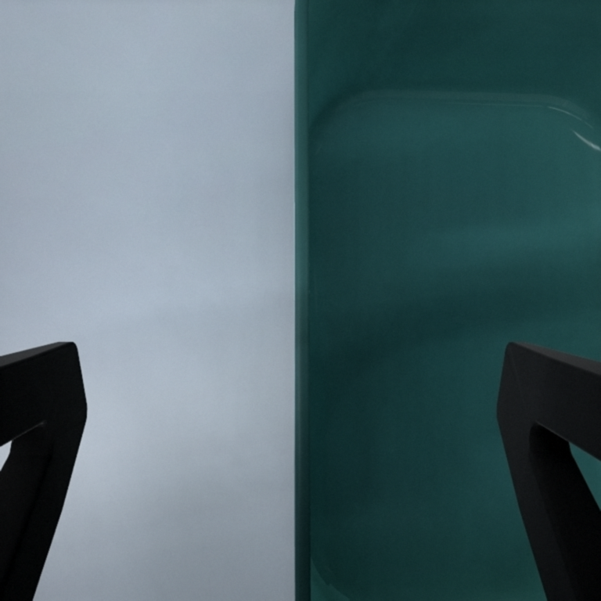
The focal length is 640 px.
Operator: I'd like the distance from the camera to pixel (336, 458). Answer in inches. Just the number.
Robot: 10.7
Operator: From the camera, how far is pixel (451, 343)? Answer in inches. Just the number.
Robot: 11.0
Operator: What distance is there between pixel (197, 195) and pixel (454, 125)? Answer in inches. Just the number.
Robot: 4.7
Operator: Measure how far pixel (568, 191) and pixel (336, 458) are from each other. Answer in inches. Just the number.
Robot: 6.2
Operator: Estimate the camera's range to pixel (454, 125). Answer in inches. Just the number.
Robot: 11.4
Operator: Estimate the camera's range to pixel (130, 361). Answer in inches. Just the number.
Robot: 10.7
